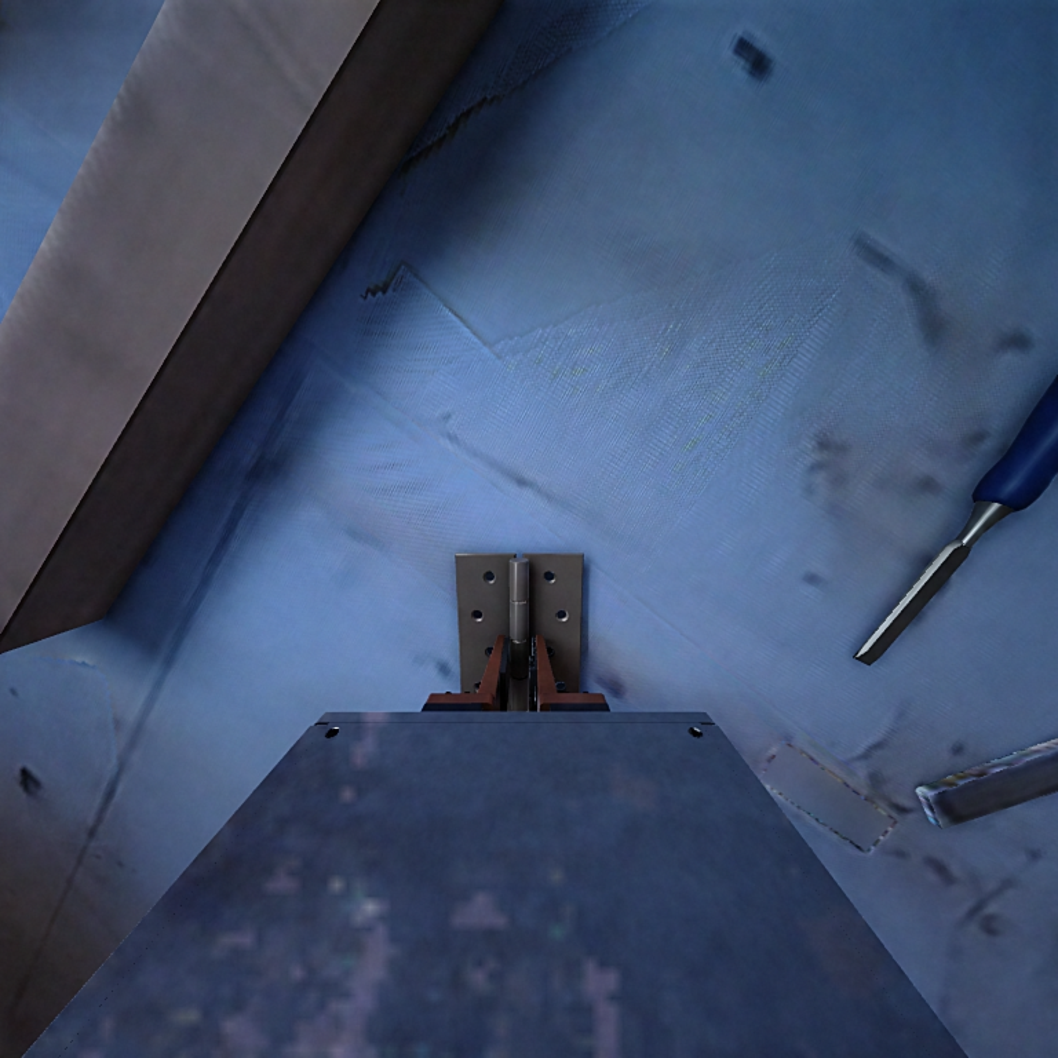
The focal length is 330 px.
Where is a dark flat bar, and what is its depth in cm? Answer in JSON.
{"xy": [941, 798], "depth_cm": 22.2}
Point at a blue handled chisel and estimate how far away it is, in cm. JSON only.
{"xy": [1002, 489], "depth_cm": 17.7}
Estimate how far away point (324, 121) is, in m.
0.13
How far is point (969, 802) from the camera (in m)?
0.22
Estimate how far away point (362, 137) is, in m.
0.14
